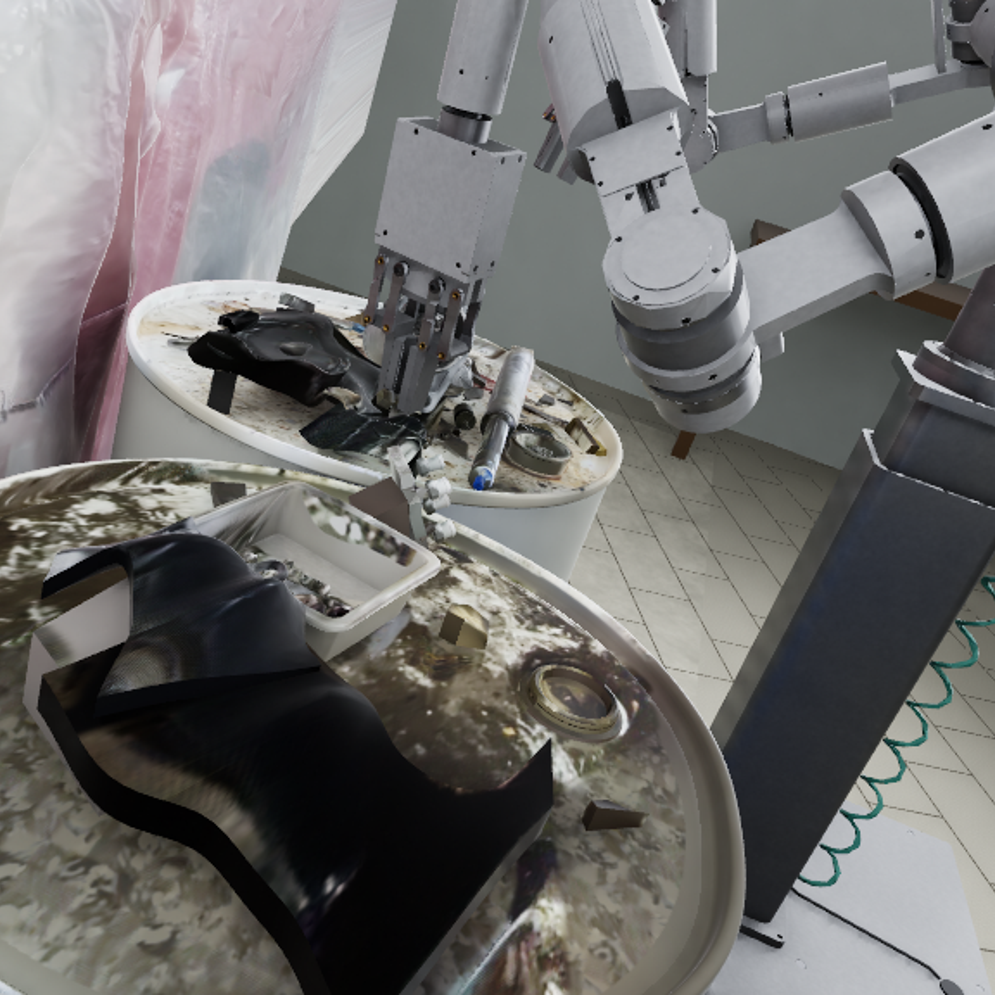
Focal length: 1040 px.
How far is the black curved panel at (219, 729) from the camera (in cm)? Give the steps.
Actual size ≈ 28.0 cm
Edges: (52, 620), (481, 901)
Apparent size = √((481 − 52)² + (901 − 620)²) = 513 px
Depth = focal length × actual size / apparent size = 1040 × 28.0 / 513 = 56.8 cm
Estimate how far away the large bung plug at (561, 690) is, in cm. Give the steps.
Actual size ≈ 6.6 cm
Edges: (531, 675), (617, 718)
Apparent size = √((617 − 531)² + (718 − 675)²) = 96 px
Depth = focal length × actual size / apparent size = 1040 × 6.6 / 96 = 71.5 cm
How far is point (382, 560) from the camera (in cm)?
79.7
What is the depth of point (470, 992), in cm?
50.0
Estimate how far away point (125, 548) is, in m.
0.617
